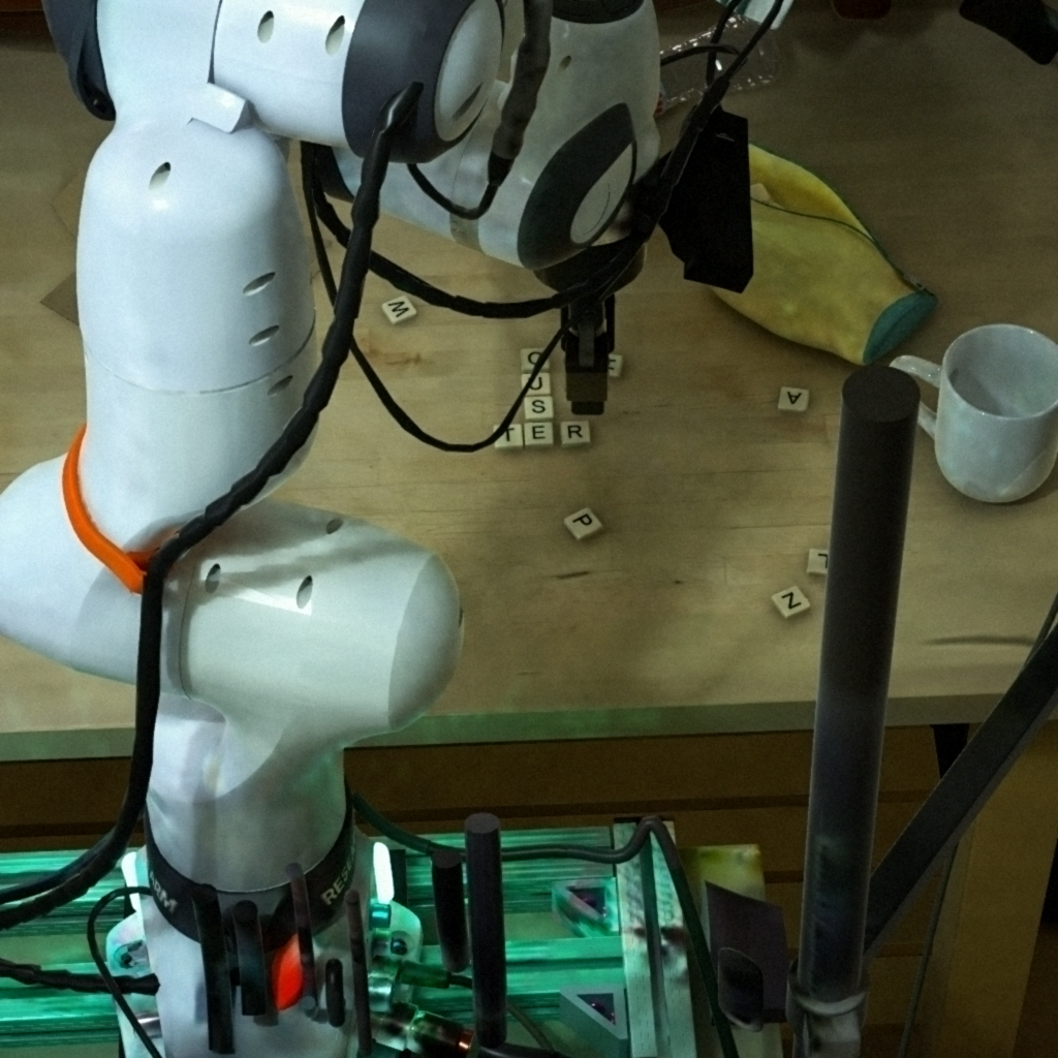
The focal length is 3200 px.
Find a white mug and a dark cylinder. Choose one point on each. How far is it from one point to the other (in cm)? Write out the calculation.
White mug: pixel (990, 373), depth ≈ 208.5 cm
Dark cylinder: pixel (483, 942), depth ≈ 162.5 cm
Difference across the image ≈ 44.9 cm
Depth difference = 208.5 − 162.5 = 46.0 cm
Total distance = √(difference across the image² + depth difference²) = √(44.9² + 46.0²) = 64.3 cm
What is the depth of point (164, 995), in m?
1.79
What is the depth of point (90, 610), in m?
1.60
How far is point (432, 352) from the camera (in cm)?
217.7
